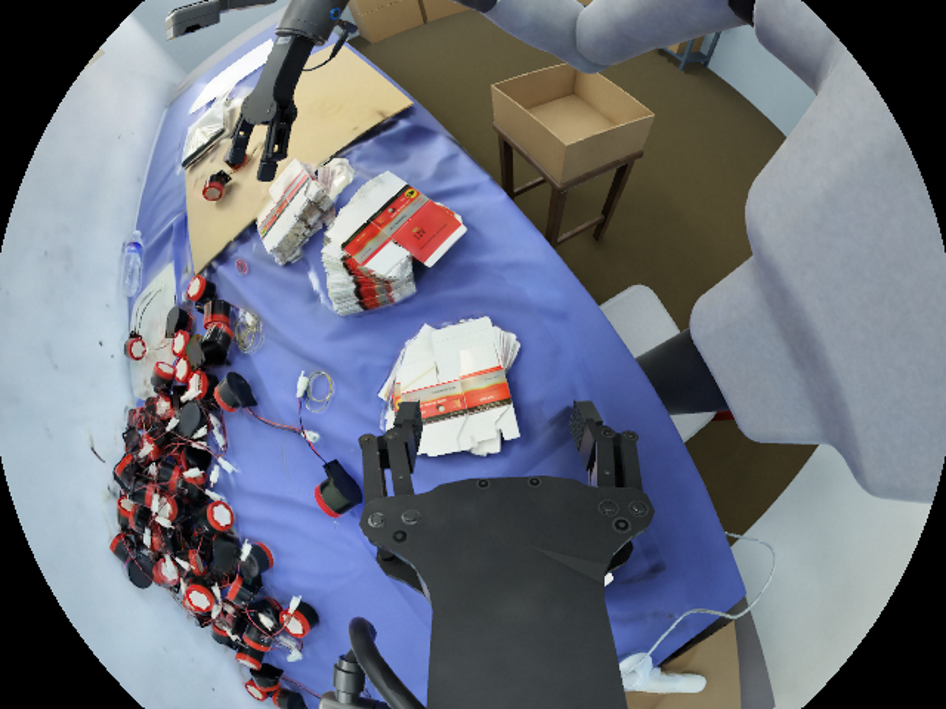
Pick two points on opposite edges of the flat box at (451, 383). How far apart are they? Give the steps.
Physical span ≈ 15.6 cm
Opposite edges: (438, 329), (468, 448)
Span in pixels = √((468 - 438)² + (448 - 329)²) = 123 px
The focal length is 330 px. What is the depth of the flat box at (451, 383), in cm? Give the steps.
Distance from the camera = focal length · physical span / span in pixels = 330 · 15.6 / 123 = 41.9 cm
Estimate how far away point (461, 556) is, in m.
0.077
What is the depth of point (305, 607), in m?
0.371
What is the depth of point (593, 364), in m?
0.411
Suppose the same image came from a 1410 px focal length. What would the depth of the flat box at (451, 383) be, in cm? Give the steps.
Distance from the camera = focal length · physical span / span in pixels = 1410 · 15.6 / 123 = 178.8 cm
